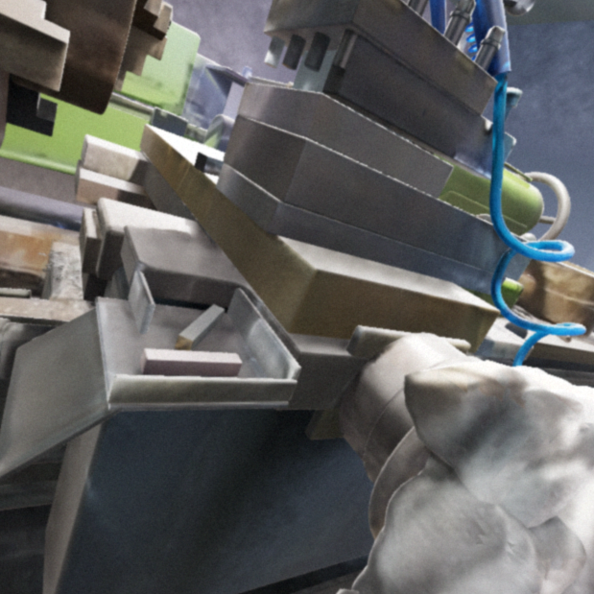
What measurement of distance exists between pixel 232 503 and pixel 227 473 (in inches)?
1.80

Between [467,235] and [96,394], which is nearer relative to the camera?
[96,394]

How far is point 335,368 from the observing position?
0.258 m

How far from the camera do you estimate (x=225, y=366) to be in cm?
22.3

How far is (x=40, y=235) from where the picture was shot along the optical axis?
24.61 inches

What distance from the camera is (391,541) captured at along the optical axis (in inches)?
7.53

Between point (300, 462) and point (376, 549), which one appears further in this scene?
point (300, 462)

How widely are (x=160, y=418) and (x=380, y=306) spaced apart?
17.8 centimetres

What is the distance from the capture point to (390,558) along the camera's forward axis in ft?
0.620

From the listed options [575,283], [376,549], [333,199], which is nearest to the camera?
[376,549]

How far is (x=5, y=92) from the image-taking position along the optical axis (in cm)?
44.1

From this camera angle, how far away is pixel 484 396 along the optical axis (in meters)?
0.179

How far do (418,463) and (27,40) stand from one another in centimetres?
39.9

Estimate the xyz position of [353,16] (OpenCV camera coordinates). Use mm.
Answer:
(33, -165, 234)

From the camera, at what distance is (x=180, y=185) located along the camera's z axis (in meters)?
0.501

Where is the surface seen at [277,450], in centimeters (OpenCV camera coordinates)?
(-1.8, 14.2, 36.6)

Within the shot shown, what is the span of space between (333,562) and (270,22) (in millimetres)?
632

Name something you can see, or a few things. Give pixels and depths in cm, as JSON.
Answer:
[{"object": "off-white curved handle", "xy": [564, 201], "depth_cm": 86.6}, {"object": "blue coiled air hose", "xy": [535, 246], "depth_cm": 39.3}, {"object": "small metal tray", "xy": [46, 411], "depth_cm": 18.7}, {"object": "square tool post", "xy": [375, 59], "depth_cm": 25.9}]
